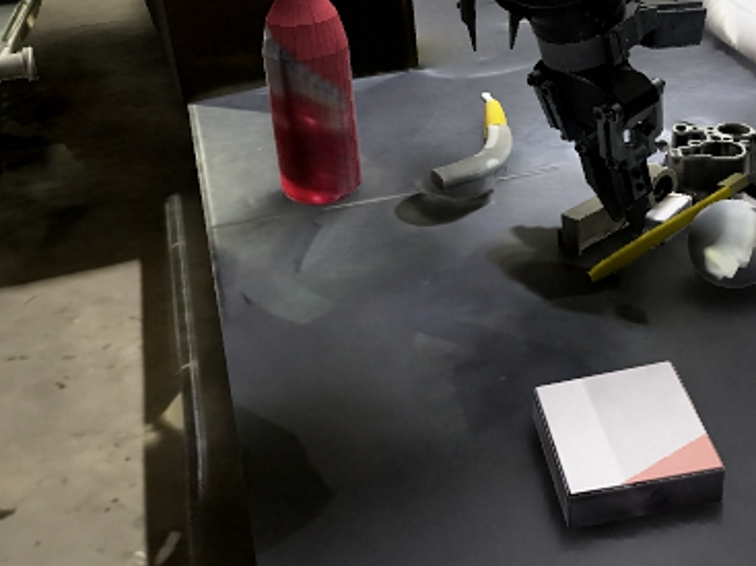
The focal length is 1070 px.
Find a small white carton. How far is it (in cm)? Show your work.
Location: (621, 437)
Edges: (546, 459), (704, 429)
Size in pixels = √((704 − 546)² + (459 − 429)²) = 161 px
True size ≈ 8.1 cm
Distance = focal length × true size / size in pixels = 1070 × 8.1 / 161 = 53.8 cm
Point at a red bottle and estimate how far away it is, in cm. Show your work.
Location: (322, 112)
Edges: (267, 94), (352, 82)
Size in pixels = √((352 − 267)² + (94 − 82)²) = 86 px
True size ≈ 6.7 cm
Distance = focal length × true size / size in pixels = 1070 × 6.7 / 86 = 83.4 cm
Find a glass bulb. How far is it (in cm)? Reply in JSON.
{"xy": [750, 256], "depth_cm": 66.7}
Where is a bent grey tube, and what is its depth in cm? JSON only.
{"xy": [483, 169], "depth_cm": 88.1}
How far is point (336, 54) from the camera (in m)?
0.823
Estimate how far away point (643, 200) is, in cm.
69.5
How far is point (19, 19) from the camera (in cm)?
111.7
